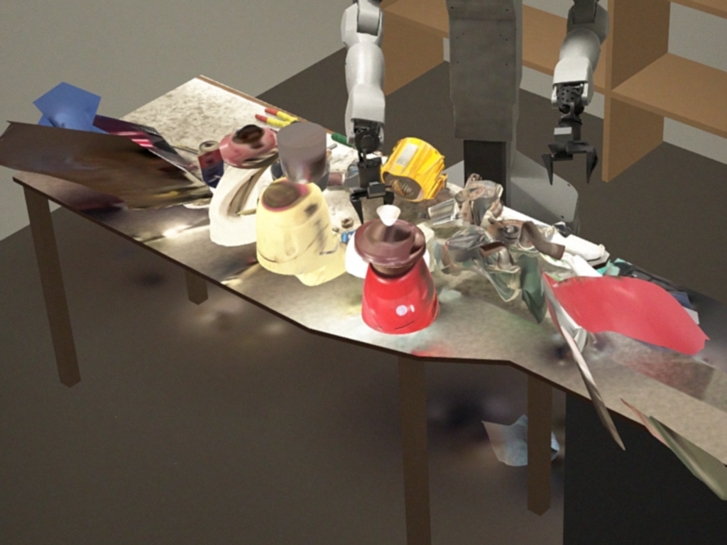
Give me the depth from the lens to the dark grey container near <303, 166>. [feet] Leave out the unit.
14
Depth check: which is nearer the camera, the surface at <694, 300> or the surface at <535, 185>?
surface at <694, 300>
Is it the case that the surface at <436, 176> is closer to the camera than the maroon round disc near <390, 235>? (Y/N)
N.
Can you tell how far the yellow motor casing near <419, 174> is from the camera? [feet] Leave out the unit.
15
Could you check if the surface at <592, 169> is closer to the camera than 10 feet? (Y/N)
N.
